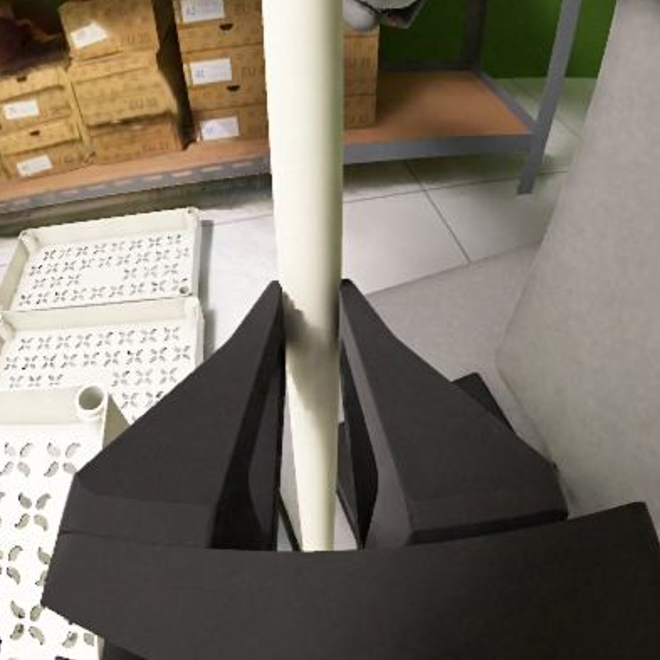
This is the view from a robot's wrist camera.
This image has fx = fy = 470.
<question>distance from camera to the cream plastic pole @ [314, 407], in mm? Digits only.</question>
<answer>133</answer>
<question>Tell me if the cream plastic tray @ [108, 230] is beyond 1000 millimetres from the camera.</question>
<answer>No</answer>
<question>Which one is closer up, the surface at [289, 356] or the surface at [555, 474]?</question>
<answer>surface at [555, 474]</answer>
